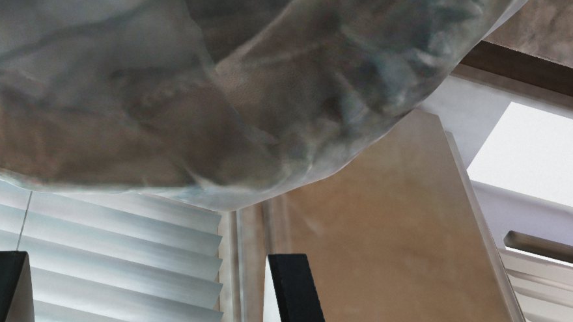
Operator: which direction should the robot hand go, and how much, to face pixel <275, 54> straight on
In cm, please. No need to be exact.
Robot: 4 centimetres right, 0 centimetres up.
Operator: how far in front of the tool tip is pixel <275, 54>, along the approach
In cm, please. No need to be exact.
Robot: 16 centimetres.
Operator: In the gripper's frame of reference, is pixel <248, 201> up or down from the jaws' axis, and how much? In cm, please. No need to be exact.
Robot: 4 centimetres down.
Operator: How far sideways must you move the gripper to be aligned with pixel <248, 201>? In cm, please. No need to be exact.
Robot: 3 centimetres right.
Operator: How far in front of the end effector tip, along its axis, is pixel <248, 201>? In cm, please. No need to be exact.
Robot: 13 centimetres.
